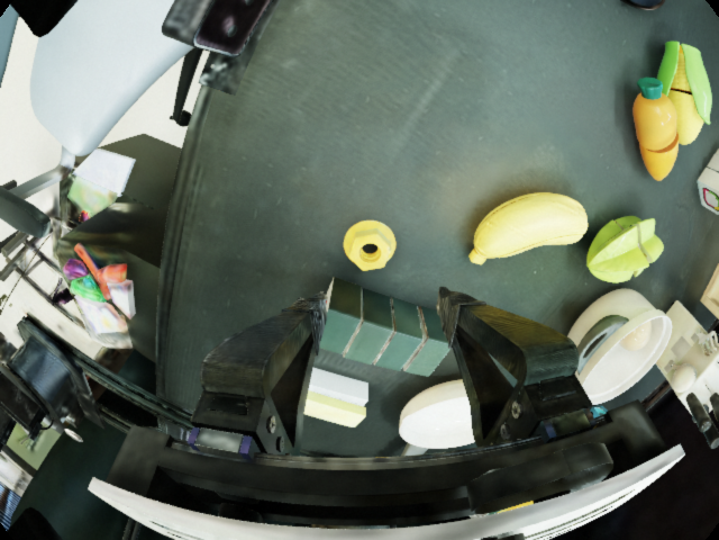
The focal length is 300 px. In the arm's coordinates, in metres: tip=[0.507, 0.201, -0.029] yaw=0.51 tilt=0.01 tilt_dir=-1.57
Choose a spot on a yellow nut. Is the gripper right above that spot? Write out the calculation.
Yellow nut: pixel (387, 236)
Where the gripper would land: (378, 250)
Gap right in the picture ≈ 0.005 m
Gap up in the picture ≈ 0.007 m
Picture right, in the arm's axes = (cos(yaw), sin(yaw)) = (cos(0.51), sin(0.51)) = (0.873, 0.488)
Picture up, in the arm's axes = (-sin(yaw), cos(yaw)) = (-0.488, 0.873)
Move = gap right × picture right + gap up × picture up = 0.005 × (0.873, 0.488) + 0.007 × (-0.488, 0.873) = (0.001, 0.009) m
New position = tip + move = (0.507, 0.201) + (0.001, 0.009) = (0.508, 0.210) m
Distance to move = √(0.001² + 0.009²) = 0.009 m
Lined up (within 0.02 m)? 0.009 < 0.02, so yes
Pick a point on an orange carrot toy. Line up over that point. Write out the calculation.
Orange carrot toy: pixel (653, 123)
Where the gripper would land: (378, 250)
Gap right in the picture ≈ 0.183 m
Gap up in the picture ≈ 0.105 m
Picture right, in the arm's axes = (cos(yaw), sin(yaw)) = (cos(0.51), sin(0.51)) = (0.873, 0.488)
Picture up, in the arm's axes = (-sin(yaw), cos(yaw)) = (-0.488, 0.873)
Move = gap right × picture right + gap up × picture up = 0.183 × (0.873, 0.488) + 0.105 × (-0.488, 0.873) = (0.109, 0.181) m
New position = tip + move = (0.507, 0.201) + (0.109, 0.181) = (0.616, 0.382) m
Distance to move = √(0.109² + 0.181²) = 0.211 m
Lined up already (within 0.02 m)? 0.211 ≥ 0.02, so no
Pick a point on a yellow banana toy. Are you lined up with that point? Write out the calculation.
Yellow banana toy: pixel (504, 226)
Where the gripper would land: (378, 250)
Gap right in the picture ≈ 0.073 m
Gap up in the picture ≈ 0.024 m
Picture right, in the arm's axes = (cos(yaw), sin(yaw)) = (cos(0.51), sin(0.51)) = (0.873, 0.488)
Picture up, in the arm's axes = (-sin(yaw), cos(yaw)) = (-0.488, 0.873)
Move = gap right × picture right + gap up × picture up = 0.073 × (0.873, 0.488) + 0.024 × (-0.488, 0.873) = (0.052, 0.057) m
New position = tip + move = (0.507, 0.201) + (0.052, 0.057) = (0.559, 0.258) m
Distance to move = √(0.052² + 0.057²) = 0.077 m
Lined up (within 0.02 m)? 0.077 ≥ 0.02, so no
